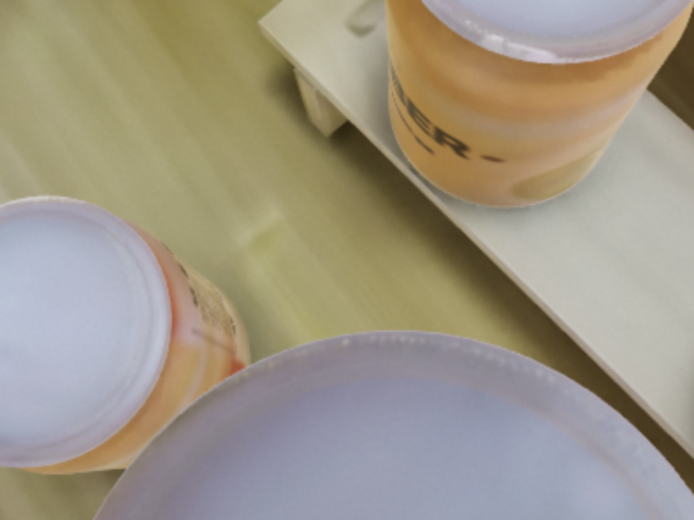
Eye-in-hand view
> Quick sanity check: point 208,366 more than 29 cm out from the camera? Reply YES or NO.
NO
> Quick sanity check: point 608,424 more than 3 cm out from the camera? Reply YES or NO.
YES
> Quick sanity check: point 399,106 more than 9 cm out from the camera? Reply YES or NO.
YES
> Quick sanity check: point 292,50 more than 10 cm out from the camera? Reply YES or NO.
YES
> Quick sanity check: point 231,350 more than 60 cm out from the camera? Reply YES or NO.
NO
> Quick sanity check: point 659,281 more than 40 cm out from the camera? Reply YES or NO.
NO
